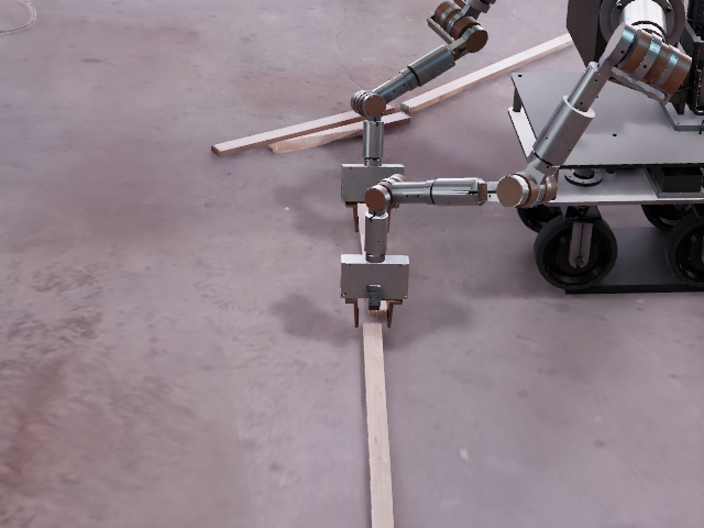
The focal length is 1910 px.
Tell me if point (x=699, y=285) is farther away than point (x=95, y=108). no
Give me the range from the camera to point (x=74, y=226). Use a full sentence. Point (x=74, y=226) sits 4.55 metres from the camera.
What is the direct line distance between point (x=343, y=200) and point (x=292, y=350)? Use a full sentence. Taking depth into account, point (x=343, y=200) and point (x=292, y=350) are 0.48 metres apart.
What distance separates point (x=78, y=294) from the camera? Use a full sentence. In camera coordinates, point (x=78, y=294) has a depth of 4.29 metres.
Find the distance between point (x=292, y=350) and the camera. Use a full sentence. From the lens, point (x=292, y=350) is about 4.12 metres away.
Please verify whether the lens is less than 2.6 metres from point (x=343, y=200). no
